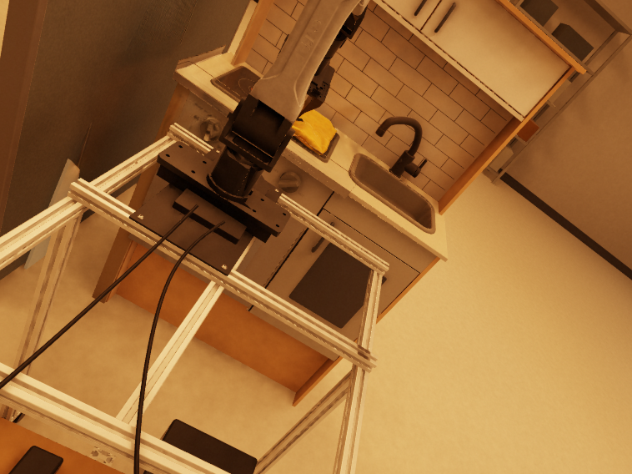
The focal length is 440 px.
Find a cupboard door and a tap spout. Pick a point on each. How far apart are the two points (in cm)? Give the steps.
Cupboard door: pixel (518, 80), depth ≈ 95.3 cm
Tap spout: pixel (414, 123), depth ≈ 102.2 cm
Difference in the image plane ≈ 22.3 cm
Depth difference = 102.2 - 95.3 = 6.9 cm
Total distance = √(difference in the image plane² + depth difference²) = √(22.3² + 6.9²) = 23.3 cm
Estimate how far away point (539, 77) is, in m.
0.94
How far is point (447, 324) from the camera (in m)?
2.21
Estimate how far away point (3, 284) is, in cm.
108.0
